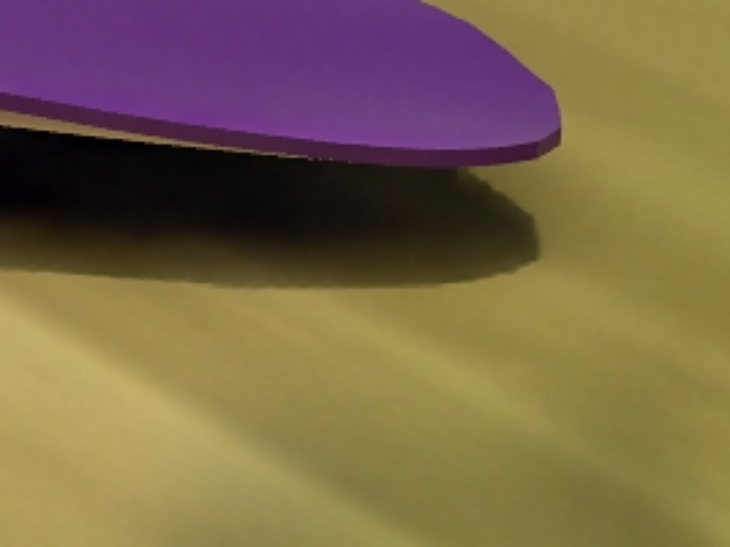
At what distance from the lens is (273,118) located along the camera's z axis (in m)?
0.361

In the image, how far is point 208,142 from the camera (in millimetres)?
346

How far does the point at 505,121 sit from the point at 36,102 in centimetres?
3.4

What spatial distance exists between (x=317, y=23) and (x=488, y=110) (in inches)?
0.84

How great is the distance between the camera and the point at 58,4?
0.384 m

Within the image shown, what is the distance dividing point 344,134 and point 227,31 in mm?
25

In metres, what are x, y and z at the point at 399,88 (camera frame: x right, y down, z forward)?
(0.002, -0.013, 0.365)

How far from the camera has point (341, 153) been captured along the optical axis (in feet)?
1.137

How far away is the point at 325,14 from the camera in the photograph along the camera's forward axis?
37.7 centimetres

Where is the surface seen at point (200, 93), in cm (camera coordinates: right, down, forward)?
(-1.2, -1.3, 36.8)

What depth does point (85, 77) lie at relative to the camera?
0.373 metres

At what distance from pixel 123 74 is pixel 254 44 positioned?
0.033 feet

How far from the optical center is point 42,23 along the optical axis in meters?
0.382

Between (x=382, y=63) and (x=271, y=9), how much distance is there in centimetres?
1.3

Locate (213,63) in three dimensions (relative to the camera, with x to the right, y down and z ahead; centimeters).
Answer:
(-1.1, -1.5, 37.3)

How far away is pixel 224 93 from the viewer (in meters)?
0.368

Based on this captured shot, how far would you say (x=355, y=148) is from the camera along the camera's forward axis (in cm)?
34.7

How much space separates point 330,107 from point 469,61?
12 millimetres
